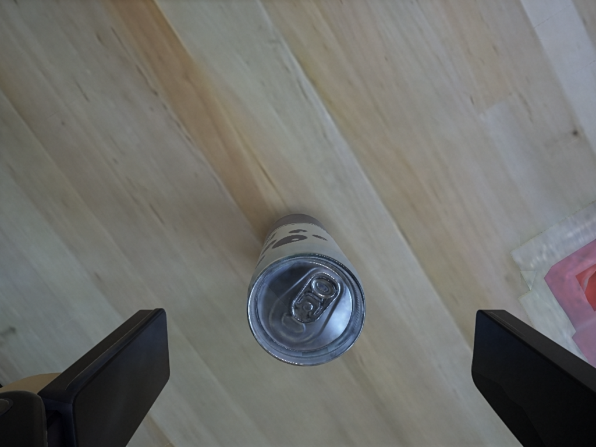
**Find the depth of the spot at pixel (x=105, y=56).
a. 518 millimeters
b. 244 millimeters**
b. 244 millimeters

**Estimate the camera's range to the spot at pixel (x=547, y=168).
a. 484 millimeters
b. 264 millimeters
c. 79 millimeters
d. 144 millimeters**
b. 264 millimeters

**Let me know the depth of the spot at pixel (x=524, y=424).
a. 139 millimeters
b. 69 millimeters**
b. 69 millimeters

**Based on this photo, what's the distance between the spot at pixel (x=176, y=367) and the spot at pixel (x=70, y=277)?
a. 116 millimeters
b. 201 millimeters**
a. 116 millimeters

**What's the range from the camera to the spot at pixel (x=176, y=367)?
a. 136 millimeters
b. 65 millimeters
c. 281 millimeters
d. 582 millimeters**
c. 281 millimeters

**what is distance of the spot at pixel (x=70, y=277) to the camera
a. 435 millimeters
b. 707 millimeters
c. 268 millimeters
d. 1148 millimeters**
c. 268 millimeters

**What's the camera's distance to the spot at pixel (x=404, y=34)?
a. 1144 millimeters
b. 247 millimeters
c. 2461 millimeters
d. 532 millimeters**
b. 247 millimeters

